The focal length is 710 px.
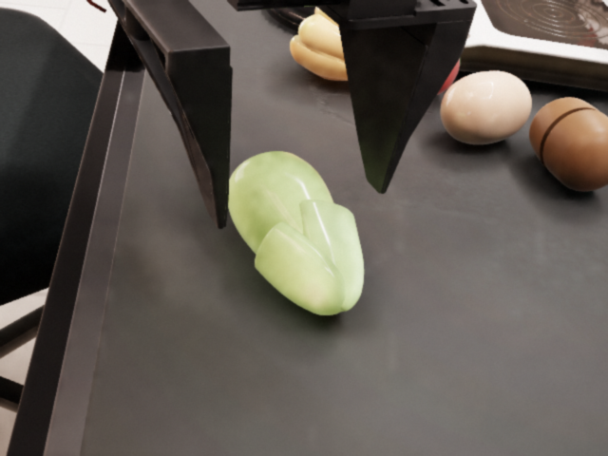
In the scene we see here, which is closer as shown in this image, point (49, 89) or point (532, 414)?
point (532, 414)

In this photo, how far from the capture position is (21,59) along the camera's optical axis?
0.867 meters

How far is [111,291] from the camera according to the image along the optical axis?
297 mm

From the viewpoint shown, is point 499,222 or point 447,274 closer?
point 447,274

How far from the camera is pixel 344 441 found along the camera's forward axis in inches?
10.11

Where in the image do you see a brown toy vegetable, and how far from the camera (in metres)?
(541,127), 0.406 metres

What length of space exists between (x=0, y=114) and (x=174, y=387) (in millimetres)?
605

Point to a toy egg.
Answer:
[497, 109]

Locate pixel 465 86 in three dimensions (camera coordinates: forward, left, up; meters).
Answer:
(0.408, -0.093, 0.081)

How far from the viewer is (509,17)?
51.7 centimetres

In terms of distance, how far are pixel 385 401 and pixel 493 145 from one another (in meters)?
0.222

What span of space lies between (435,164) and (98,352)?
227mm

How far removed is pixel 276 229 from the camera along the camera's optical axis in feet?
0.942

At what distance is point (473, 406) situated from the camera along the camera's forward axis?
0.913 ft

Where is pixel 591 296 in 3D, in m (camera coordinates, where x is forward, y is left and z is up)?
(0.341, -0.138, -0.033)

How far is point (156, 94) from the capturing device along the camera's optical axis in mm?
427

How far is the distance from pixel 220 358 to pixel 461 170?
20.1 cm

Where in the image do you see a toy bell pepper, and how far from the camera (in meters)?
[323, 69], 0.450 meters

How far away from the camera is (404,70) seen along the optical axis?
0.927 ft

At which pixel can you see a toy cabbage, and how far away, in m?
(263, 198), 0.300 m

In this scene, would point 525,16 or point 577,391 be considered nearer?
point 577,391
